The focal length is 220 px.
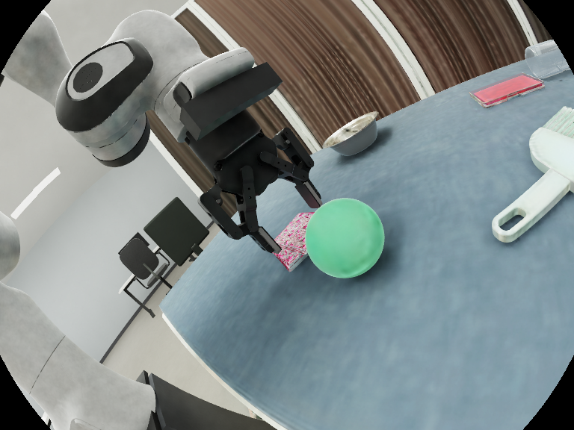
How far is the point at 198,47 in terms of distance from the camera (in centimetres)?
18.2

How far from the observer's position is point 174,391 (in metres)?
0.236

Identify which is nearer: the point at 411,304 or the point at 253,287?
the point at 411,304

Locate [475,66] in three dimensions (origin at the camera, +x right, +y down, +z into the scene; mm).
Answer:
(643, -505, 426)

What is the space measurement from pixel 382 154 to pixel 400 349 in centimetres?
30.0

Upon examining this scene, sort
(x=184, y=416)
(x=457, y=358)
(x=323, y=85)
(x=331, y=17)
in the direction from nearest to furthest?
(x=457, y=358), (x=184, y=416), (x=331, y=17), (x=323, y=85)

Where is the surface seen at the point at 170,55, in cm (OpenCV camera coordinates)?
(-11.6, -15.8, 15.6)

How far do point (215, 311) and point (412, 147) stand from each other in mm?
366

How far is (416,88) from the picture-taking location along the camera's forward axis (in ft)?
1.962

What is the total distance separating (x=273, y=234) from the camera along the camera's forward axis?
1.185 feet

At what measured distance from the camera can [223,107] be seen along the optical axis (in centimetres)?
14.8

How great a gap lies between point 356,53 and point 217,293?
0.858 metres

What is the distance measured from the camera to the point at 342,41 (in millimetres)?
613

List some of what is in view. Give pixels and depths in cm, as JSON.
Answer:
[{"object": "bowl", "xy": [354, 135], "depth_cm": 36.0}, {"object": "red flat box", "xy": [481, 95], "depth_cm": 21.2}, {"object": "green ball", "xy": [330, 242], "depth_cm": 14.3}, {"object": "light green hand brush", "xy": [531, 200], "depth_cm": 8.1}]

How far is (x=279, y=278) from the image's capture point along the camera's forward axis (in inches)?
9.71

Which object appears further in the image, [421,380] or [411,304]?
[411,304]

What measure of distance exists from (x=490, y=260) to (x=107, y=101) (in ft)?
1.023

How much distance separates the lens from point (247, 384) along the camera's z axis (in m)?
0.142
